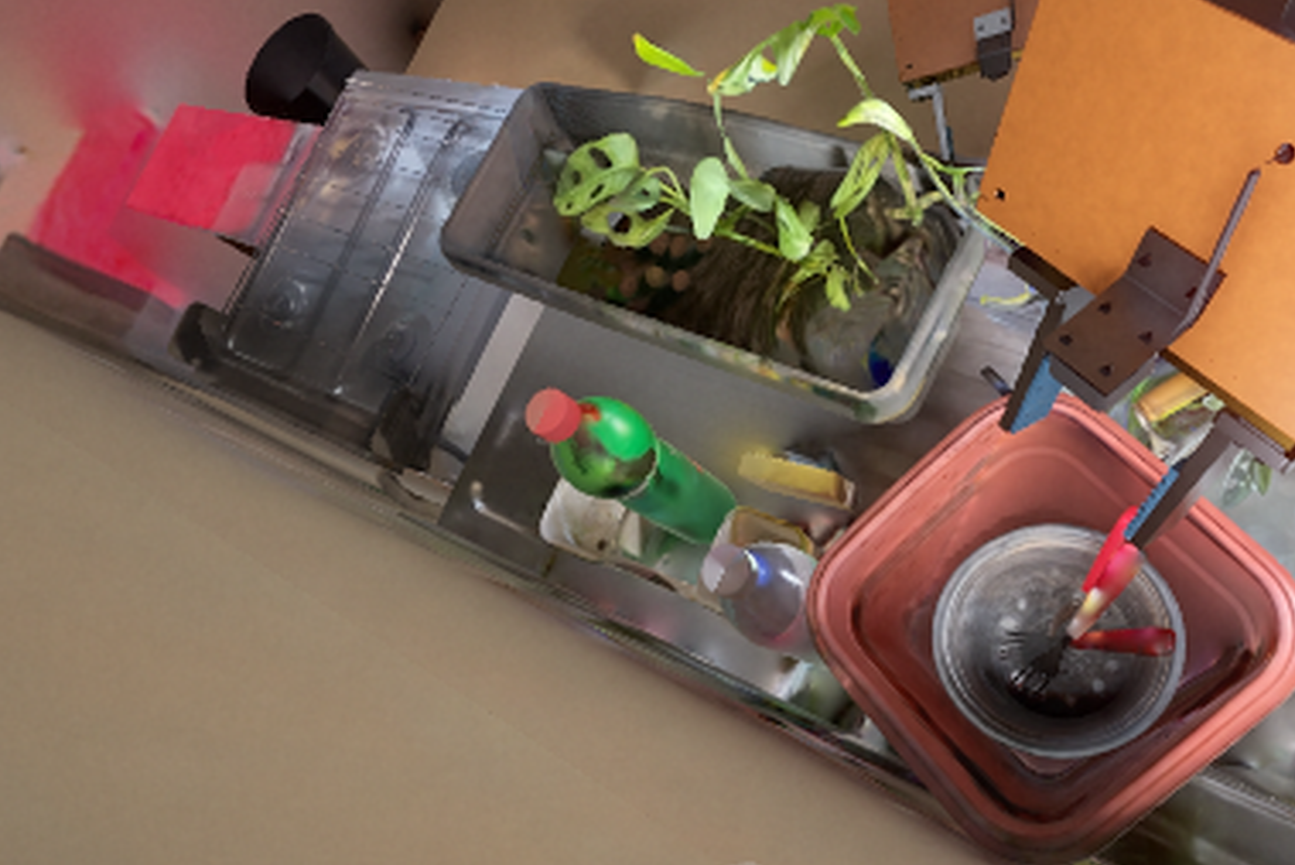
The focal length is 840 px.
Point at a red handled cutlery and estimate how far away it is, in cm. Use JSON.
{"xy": [1119, 579], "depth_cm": 53.5}
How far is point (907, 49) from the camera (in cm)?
69.9
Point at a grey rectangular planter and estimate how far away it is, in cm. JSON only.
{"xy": [585, 176], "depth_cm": 58.7}
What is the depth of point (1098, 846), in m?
0.443
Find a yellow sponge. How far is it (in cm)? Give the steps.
Pixel: (753, 466)
Endpoints: (738, 465), (859, 495)
Size in the image = sqrt((859 - 738)^2 + (495 - 465)^2) = 125 px
Real size ≈ 10.9 cm
Depth = focal length * real size / size in the image = 840 * 10.9 / 125 = 73.2 cm
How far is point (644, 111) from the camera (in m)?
0.774
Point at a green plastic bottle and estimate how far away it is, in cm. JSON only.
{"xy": [695, 511], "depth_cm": 72.3}
